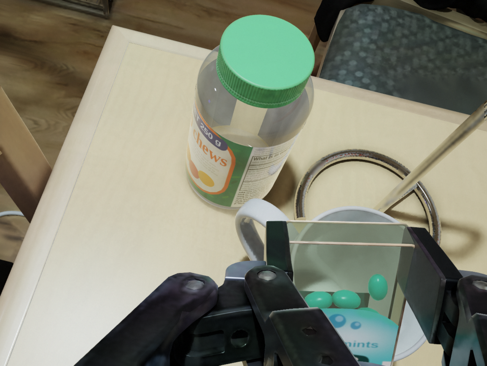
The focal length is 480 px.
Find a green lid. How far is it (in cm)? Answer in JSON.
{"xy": [266, 45], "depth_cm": 29.0}
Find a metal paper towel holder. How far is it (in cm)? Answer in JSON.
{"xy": [433, 158], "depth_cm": 30.7}
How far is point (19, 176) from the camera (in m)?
0.37
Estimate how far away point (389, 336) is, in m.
0.17
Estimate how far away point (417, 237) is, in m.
0.15
